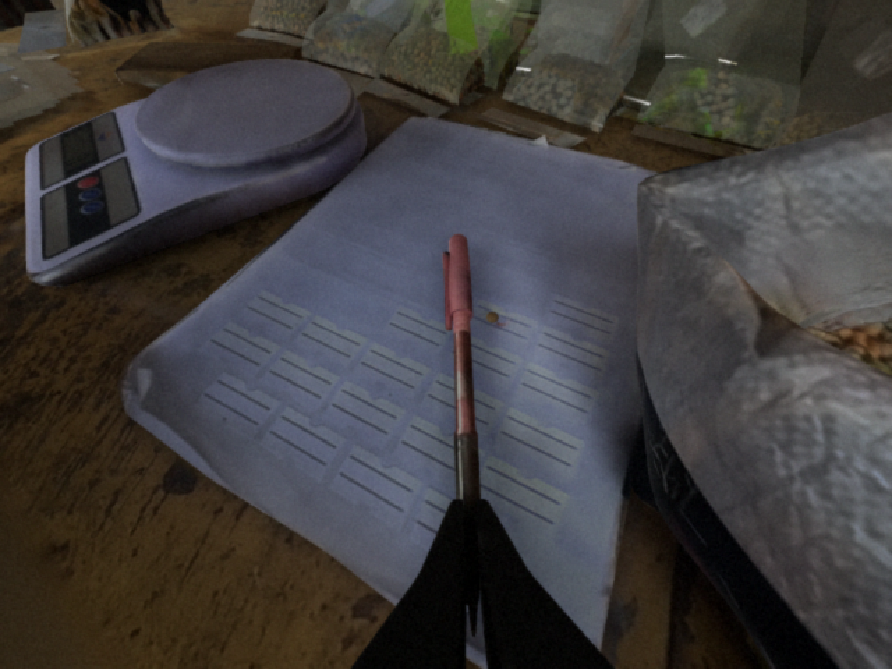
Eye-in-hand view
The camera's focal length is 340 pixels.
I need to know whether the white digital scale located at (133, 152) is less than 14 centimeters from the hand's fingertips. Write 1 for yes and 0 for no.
0
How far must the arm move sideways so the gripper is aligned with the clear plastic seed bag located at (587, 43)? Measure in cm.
right 11.3
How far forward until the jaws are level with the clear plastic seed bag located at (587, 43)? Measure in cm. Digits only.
29.7
